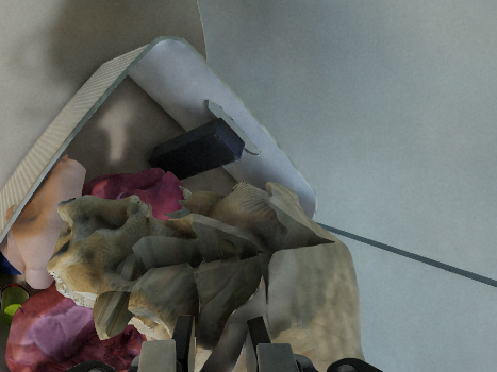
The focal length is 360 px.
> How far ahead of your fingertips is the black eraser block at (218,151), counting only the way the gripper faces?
28.3 cm
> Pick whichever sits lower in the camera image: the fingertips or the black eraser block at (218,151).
the fingertips
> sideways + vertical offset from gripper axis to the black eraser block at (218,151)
left: 0.1 cm; up: 8.3 cm
